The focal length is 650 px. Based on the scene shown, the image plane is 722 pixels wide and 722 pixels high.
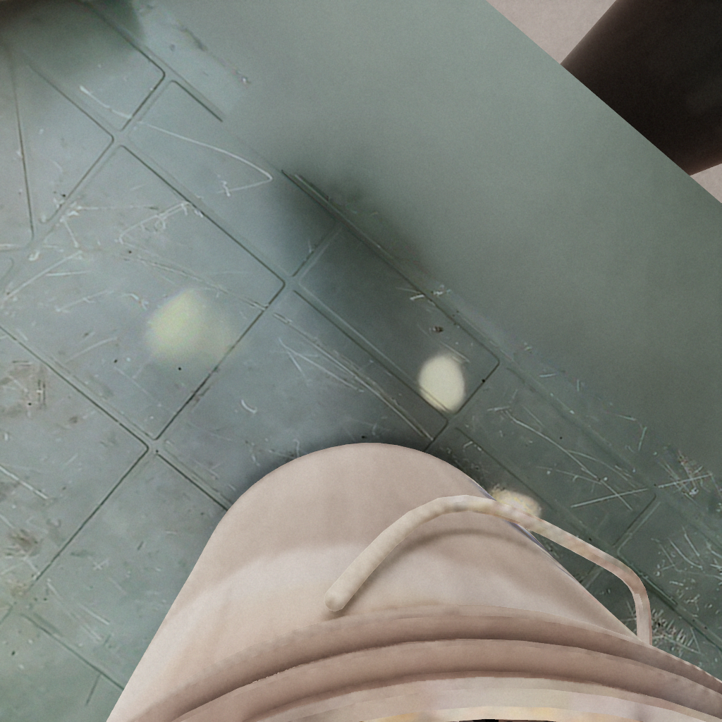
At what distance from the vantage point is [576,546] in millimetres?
211

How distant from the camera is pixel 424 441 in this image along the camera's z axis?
339 mm

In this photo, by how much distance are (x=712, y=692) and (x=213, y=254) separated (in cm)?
27.8

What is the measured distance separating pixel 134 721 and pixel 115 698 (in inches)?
10.44

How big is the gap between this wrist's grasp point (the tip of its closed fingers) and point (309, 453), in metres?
0.16

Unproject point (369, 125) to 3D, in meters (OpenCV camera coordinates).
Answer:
(0.004, -0.118, 0.326)

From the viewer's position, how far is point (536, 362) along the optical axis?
0.34 m

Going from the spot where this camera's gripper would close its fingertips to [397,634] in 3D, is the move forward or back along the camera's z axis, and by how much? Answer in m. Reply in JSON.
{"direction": "back", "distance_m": 0.066}

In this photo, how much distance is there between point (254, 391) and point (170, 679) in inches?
7.70

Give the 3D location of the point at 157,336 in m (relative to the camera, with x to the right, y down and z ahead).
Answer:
(-0.103, -0.012, 0.331)

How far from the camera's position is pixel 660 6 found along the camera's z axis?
33.0 centimetres

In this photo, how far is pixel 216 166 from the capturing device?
326 millimetres

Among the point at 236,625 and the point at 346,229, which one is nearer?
the point at 236,625

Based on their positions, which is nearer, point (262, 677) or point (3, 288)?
point (262, 677)

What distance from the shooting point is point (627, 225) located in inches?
13.11

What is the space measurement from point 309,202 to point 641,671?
10.42 inches

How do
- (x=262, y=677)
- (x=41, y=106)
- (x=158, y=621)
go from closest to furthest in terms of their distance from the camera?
(x=262, y=677), (x=41, y=106), (x=158, y=621)

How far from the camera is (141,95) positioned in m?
0.32

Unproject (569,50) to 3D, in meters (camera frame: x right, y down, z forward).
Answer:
(0.251, -0.374, 0.785)

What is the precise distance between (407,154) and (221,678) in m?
0.27

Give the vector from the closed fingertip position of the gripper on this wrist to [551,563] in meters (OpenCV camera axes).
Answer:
(0.054, -0.031, 0.019)

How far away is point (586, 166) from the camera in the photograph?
0.33 metres

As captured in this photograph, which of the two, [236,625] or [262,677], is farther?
[236,625]

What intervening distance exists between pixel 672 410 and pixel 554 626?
0.25 metres

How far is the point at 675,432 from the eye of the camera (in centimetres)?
34.2

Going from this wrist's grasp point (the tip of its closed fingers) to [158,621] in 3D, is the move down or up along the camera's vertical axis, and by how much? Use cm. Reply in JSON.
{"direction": "down", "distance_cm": 4.2}

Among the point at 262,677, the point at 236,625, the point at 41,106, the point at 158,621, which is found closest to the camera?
the point at 262,677
